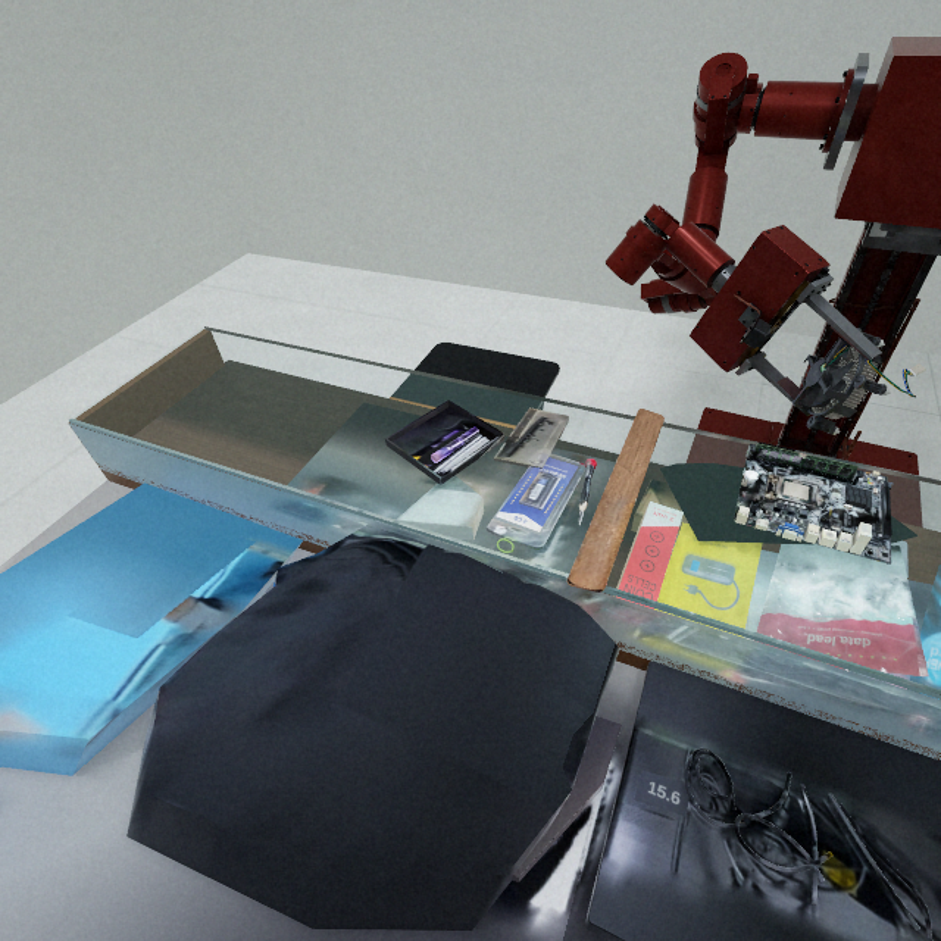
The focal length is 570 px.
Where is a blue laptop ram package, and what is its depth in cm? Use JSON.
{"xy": [556, 482], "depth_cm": 84.5}
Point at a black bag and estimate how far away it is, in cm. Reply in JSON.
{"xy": [327, 737], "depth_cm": 64.8}
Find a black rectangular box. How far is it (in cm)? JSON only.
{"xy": [653, 825], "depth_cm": 62.3}
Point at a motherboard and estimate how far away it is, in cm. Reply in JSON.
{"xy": [840, 515], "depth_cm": 77.3}
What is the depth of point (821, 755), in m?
0.66
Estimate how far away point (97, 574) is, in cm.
87.8
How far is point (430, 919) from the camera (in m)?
0.60
